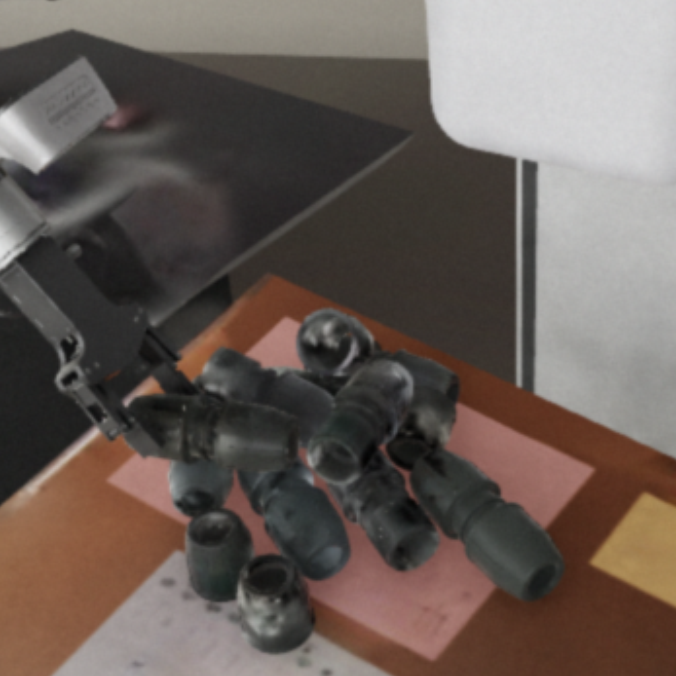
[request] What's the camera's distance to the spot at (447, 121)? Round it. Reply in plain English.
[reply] Approximately 0.82 meters.
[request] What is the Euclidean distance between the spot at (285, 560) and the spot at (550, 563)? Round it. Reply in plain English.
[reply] Close to 0.16 meters.
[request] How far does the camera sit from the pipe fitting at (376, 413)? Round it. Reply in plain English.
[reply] 0.71 meters.
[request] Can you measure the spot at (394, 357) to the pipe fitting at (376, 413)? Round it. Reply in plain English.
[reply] roughly 0.10 meters
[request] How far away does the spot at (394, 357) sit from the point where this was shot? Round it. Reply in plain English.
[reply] Maybe 0.80 meters.
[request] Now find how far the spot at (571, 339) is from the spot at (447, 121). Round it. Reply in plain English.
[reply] Straight line: 0.38 meters.
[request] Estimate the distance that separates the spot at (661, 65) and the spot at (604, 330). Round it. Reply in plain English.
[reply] It comes to 0.43 meters.
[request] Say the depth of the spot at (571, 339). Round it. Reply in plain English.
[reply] Close to 1.12 meters.
